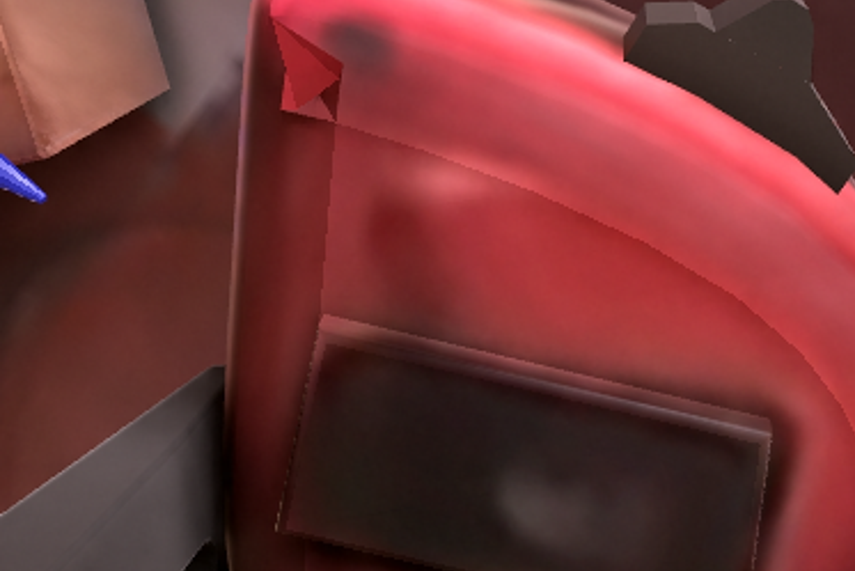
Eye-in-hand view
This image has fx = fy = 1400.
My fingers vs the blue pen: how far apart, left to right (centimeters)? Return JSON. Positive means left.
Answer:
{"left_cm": 8.7}
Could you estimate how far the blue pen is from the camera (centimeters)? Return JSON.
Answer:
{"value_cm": 20.6}
